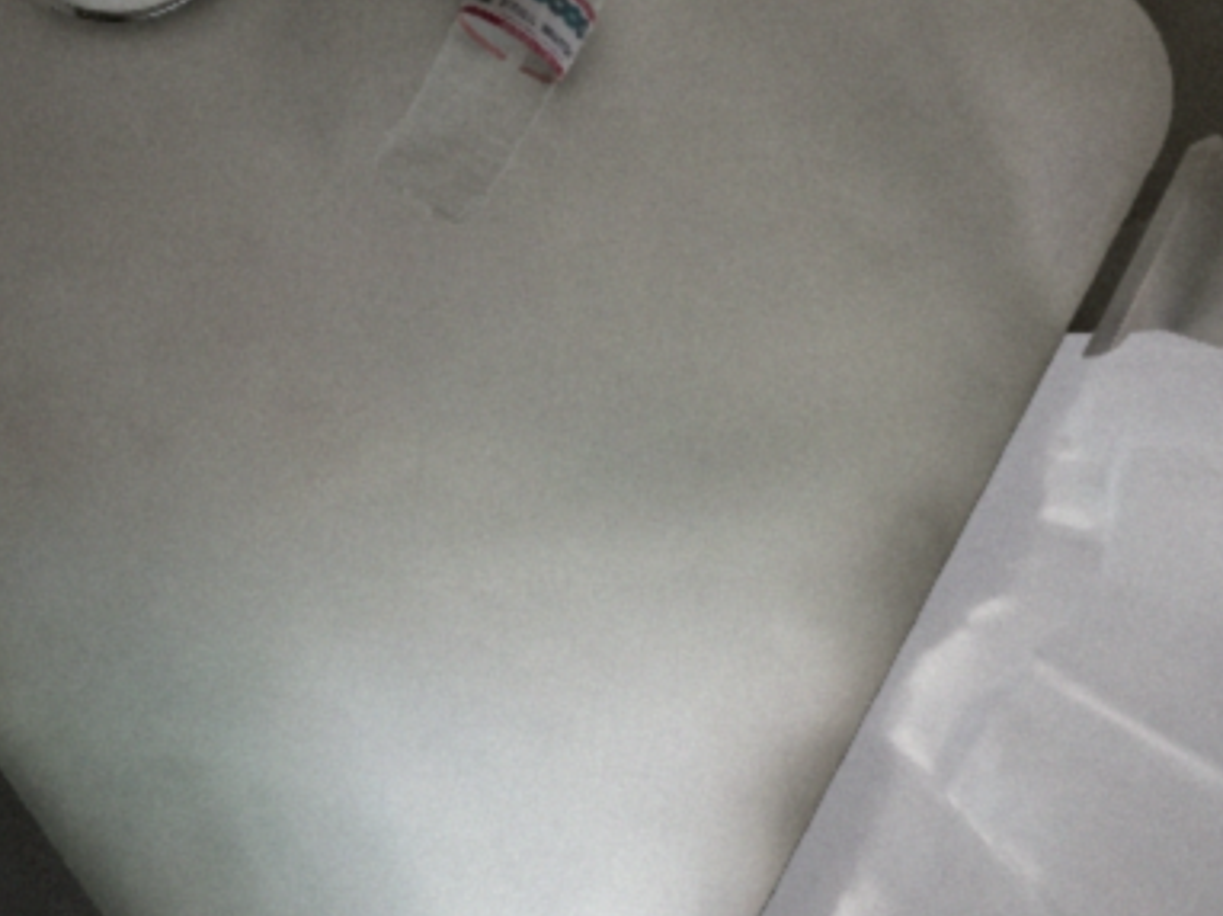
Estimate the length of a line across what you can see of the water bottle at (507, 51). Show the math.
Real size ≈ 6.0 cm
Opposite edges: (457, 22), (559, 82)
Size in pixels = √((559 − 457)² + (82 − 22)²) = 118 px
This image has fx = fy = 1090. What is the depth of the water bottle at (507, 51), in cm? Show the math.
Depth = focal length × real size ÷ size in pixels = 1090 × 6.0 ÷ 118 = 55.4 cm
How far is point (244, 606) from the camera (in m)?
0.596
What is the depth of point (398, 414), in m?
0.612
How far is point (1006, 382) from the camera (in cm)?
67.7
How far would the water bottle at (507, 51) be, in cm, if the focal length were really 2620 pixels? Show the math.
Depth = focal length × real size ÷ size in pixels = 2620 × 6.0 ÷ 118 = 133.2 cm
